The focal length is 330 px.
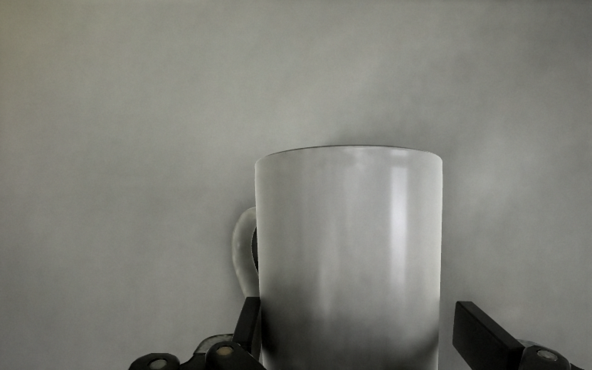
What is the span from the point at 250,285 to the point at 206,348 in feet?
0.251

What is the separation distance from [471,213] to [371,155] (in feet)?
0.312

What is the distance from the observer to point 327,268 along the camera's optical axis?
11.4 cm

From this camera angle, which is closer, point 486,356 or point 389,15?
point 486,356

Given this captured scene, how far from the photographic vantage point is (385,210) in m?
0.115

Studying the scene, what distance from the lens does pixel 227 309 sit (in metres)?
0.206

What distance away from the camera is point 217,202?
22.1 centimetres

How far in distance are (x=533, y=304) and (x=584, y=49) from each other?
0.136 m

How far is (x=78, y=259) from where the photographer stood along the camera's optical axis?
0.803 ft

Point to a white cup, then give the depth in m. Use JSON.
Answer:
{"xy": [364, 247], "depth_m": 0.113}

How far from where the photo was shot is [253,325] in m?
0.121

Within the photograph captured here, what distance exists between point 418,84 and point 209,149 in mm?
142

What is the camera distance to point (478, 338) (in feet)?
0.419

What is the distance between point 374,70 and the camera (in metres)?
0.207

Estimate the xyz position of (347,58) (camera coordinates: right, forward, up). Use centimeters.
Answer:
(3.3, 21.4, 8.2)

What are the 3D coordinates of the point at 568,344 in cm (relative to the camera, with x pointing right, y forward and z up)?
(12.8, 15.6, -7.5)

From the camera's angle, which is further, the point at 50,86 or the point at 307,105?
the point at 50,86

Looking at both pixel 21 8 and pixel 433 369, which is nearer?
pixel 433 369
